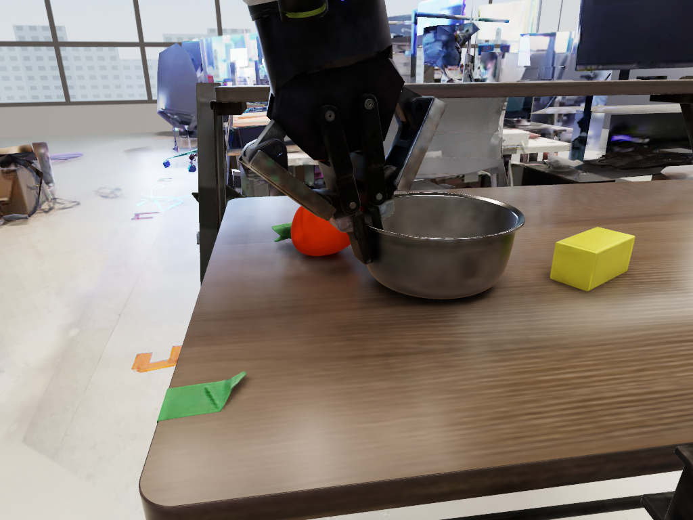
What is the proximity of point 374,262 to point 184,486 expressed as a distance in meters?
0.186

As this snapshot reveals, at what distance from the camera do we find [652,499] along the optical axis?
0.139m

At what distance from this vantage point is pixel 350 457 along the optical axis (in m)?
0.194

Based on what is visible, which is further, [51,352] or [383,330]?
[51,352]

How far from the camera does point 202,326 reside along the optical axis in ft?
0.960

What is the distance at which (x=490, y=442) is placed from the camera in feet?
0.660

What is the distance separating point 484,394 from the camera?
23.1 cm

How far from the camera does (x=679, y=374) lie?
0.803ft

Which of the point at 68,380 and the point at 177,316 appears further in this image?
the point at 177,316

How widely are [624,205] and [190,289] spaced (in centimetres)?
178.2

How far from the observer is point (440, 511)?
3.253 ft

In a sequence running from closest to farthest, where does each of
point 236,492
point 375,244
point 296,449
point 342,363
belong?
1. point 236,492
2. point 296,449
3. point 342,363
4. point 375,244

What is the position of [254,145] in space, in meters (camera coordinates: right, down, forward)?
(-0.053, -0.066, 0.276)

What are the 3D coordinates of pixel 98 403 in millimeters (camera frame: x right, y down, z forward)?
(-687, 397, 1328)

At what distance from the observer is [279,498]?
0.584ft

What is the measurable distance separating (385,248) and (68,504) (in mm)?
1073

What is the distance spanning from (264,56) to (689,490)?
0.257 m

